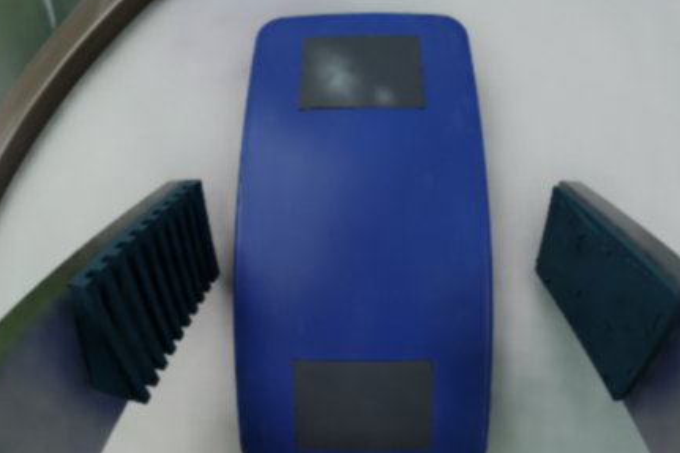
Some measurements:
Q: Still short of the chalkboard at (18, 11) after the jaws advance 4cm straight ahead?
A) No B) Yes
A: B
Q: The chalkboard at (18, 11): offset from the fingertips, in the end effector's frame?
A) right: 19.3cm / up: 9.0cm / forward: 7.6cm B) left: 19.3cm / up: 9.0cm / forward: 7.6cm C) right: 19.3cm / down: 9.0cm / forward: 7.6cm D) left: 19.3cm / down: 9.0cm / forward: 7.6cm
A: B
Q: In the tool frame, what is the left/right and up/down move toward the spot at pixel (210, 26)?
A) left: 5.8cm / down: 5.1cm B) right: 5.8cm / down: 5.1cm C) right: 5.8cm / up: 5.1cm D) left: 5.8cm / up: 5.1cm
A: D
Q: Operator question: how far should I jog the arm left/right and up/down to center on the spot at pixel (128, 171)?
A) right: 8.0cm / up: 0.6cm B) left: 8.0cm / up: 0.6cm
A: B
